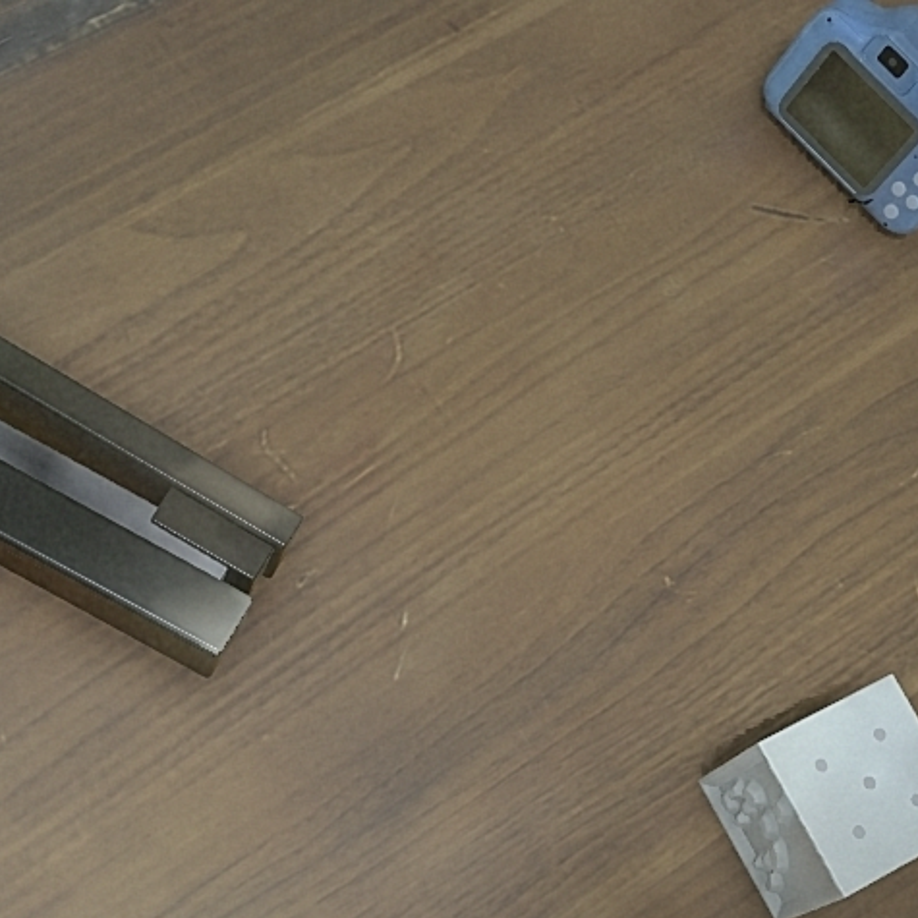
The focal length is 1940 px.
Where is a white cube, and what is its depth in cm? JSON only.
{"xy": [847, 768], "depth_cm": 59.7}
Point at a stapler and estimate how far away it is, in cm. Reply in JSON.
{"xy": [66, 522], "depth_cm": 58.8}
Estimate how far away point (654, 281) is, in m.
0.696
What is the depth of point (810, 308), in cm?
70.8
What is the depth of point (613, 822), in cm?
63.1
